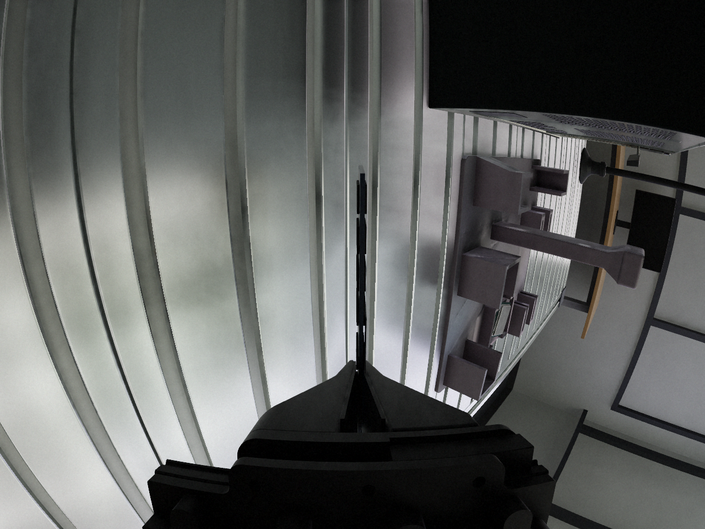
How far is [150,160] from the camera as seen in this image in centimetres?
10.8

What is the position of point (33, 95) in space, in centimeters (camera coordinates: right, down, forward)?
(-9.6, -5.1, 7.2)

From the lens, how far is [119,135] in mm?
98

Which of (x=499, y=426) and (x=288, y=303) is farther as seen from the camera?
(x=288, y=303)

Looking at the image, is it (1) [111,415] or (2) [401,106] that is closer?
(1) [111,415]

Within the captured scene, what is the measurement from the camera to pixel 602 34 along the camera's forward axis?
0.12 metres

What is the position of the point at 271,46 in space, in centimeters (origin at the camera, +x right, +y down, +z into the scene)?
(-3.3, -8.8, 12.7)

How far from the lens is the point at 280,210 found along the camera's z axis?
6.04 inches

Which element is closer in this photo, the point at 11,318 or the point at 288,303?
the point at 11,318

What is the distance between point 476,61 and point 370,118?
72 millimetres

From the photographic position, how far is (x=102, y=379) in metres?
0.11

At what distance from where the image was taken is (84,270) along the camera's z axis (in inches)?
3.91

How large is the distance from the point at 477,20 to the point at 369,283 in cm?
16.9

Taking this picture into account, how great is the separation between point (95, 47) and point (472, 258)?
268mm

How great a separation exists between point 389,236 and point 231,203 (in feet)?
0.33

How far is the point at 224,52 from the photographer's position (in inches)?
4.68

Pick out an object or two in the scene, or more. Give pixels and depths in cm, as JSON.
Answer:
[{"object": "memory module", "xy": [362, 188], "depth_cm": 10.3}, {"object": "parts holder tray", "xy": [503, 245], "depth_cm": 34.7}]

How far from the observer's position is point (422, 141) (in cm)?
21.4
